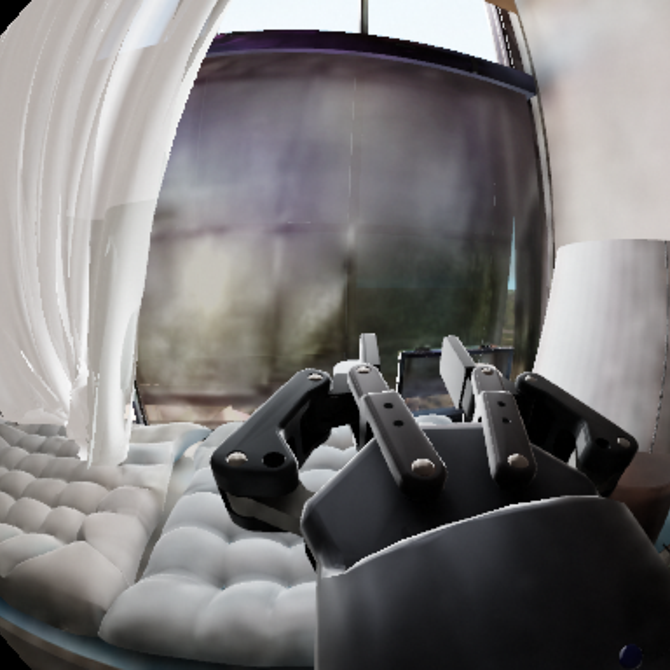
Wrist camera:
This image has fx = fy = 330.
Query: Is point (625, 264) left or right of the gripper, and by how much? Use inches.
Result: 7.4 in right
Query: In this wrist-cam shot, is point (628, 245) on the left or the right side of the fingers?
Result: right
Query: Point (653, 307) on the left side of the tool? Yes or no?
Result: no
Query: Would the gripper still be short of point (628, 245) after advancing 0.9 in in the direction it points? Yes or no?
Result: yes
